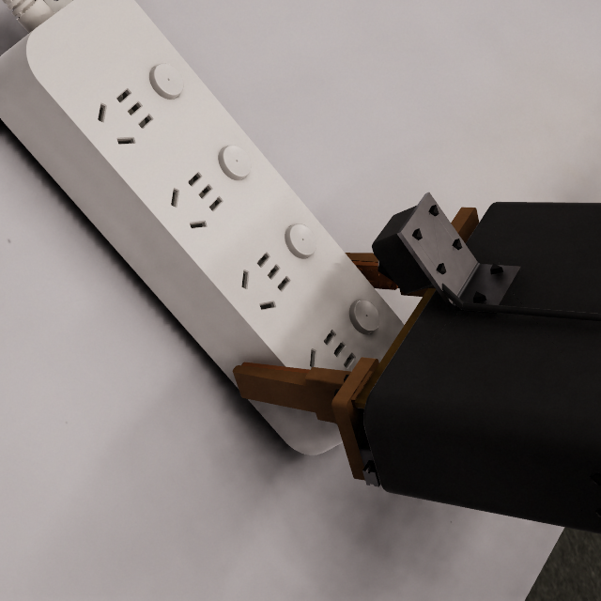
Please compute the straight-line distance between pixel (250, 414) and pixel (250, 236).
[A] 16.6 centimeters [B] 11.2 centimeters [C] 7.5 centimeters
C
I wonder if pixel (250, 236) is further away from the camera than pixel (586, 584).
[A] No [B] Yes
A
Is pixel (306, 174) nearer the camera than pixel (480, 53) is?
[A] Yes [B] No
A
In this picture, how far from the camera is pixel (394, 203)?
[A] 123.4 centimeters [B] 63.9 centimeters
B
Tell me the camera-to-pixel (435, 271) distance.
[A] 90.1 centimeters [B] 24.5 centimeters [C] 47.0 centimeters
C
